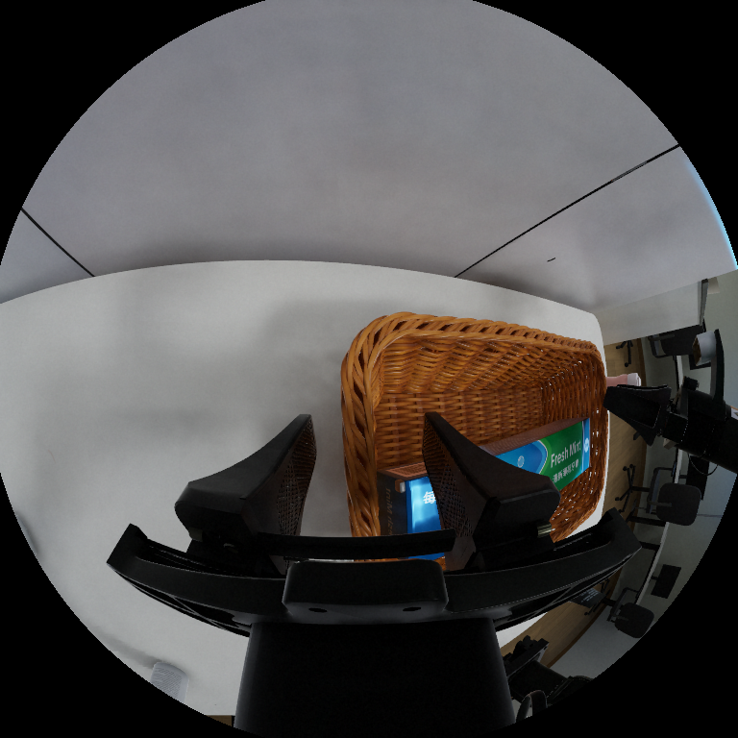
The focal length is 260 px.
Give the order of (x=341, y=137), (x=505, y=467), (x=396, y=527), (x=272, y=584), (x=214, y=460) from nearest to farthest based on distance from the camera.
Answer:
(x=272, y=584)
(x=505, y=467)
(x=341, y=137)
(x=396, y=527)
(x=214, y=460)

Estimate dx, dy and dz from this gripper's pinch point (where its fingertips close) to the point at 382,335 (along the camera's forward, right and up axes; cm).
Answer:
(0.3, 0.7, 4.4)

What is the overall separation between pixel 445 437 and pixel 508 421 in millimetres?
192

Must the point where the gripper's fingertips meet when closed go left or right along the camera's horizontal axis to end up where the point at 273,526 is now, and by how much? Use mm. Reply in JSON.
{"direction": "left", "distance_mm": 27}

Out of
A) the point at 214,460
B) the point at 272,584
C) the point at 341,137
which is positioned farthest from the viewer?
the point at 214,460

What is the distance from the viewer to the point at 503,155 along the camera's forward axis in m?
0.103

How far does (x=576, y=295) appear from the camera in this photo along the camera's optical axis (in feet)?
1.058

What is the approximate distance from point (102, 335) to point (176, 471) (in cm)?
13.4

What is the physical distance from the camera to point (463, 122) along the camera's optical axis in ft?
0.278

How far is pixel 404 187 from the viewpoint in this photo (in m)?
0.141

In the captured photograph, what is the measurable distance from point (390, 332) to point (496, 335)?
72mm

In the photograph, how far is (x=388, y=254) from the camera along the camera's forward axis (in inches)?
9.02

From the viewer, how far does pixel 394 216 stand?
0.172 meters

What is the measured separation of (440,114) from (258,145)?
0.093m

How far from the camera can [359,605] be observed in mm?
22

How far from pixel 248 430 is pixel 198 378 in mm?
56

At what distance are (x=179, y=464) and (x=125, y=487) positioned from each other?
6.3 centimetres

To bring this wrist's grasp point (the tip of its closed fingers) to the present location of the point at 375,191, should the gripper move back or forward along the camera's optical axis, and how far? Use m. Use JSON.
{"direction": "forward", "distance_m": 0.022}

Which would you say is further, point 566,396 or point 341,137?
point 566,396

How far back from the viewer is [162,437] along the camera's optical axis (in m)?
0.155

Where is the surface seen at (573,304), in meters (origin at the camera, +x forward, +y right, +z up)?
(0.365, 0.366, 0.116)

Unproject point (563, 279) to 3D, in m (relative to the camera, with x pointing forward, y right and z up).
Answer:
(0.268, 0.257, 0.119)

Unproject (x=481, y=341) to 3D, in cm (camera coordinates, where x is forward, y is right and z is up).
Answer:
(15.0, 6.8, 1.7)

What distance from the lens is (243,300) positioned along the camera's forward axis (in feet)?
0.620

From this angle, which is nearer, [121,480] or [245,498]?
[245,498]

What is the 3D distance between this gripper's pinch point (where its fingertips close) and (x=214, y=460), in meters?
0.131
